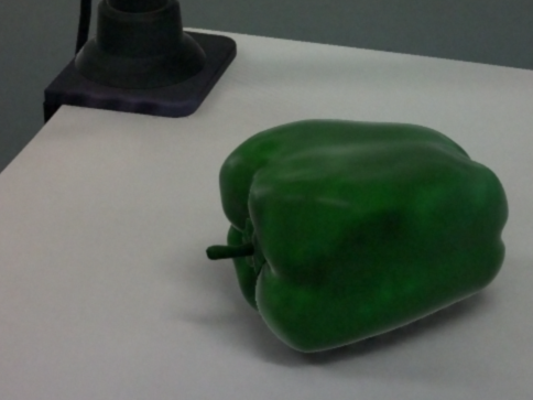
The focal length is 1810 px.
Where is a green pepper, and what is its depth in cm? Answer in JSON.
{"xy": [351, 200], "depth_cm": 56.5}
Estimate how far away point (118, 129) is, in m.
0.74
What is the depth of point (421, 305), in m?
0.59
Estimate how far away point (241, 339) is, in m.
0.61
